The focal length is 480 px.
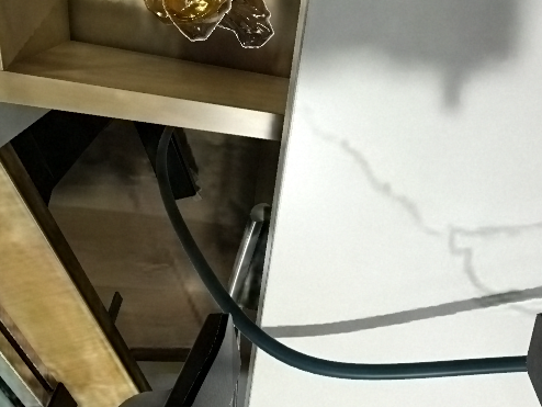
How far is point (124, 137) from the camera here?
3.883 ft

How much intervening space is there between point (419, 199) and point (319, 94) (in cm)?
7.4

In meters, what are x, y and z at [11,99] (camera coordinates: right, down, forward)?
(-0.140, -0.057, 0.305)

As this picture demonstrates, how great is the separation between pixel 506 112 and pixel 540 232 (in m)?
0.077

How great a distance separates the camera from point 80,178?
4.034ft

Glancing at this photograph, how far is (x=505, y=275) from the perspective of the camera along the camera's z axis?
25.6 centimetres

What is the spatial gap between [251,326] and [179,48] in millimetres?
231

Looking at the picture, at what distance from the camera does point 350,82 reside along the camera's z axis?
0.208 meters

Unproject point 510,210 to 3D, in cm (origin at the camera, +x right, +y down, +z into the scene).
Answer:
(12.9, 0.4, 23.6)

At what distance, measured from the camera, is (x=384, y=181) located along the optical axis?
229mm

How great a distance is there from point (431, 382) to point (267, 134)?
0.193 metres

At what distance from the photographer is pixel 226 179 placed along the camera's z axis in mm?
1229

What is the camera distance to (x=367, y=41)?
0.200 m

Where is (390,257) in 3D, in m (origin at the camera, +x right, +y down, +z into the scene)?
(0.066, 0.029, 0.249)

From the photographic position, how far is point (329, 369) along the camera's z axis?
0.248 meters

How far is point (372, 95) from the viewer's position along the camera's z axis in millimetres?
210

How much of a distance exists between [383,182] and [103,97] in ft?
0.570
